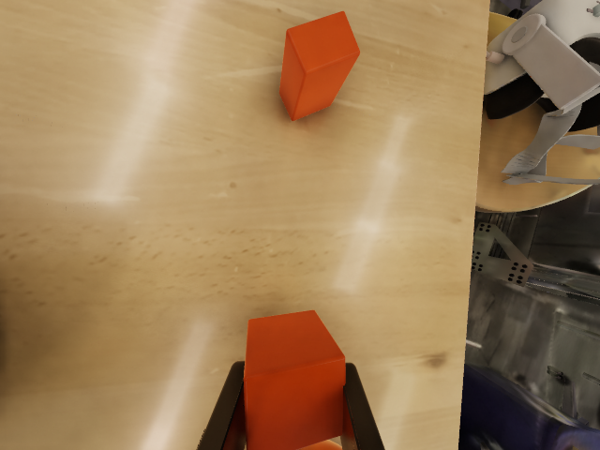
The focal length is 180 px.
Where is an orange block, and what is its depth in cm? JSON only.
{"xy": [308, 382], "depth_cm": 5.7}
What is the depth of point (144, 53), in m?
0.095
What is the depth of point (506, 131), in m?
0.292
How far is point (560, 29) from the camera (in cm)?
19.7
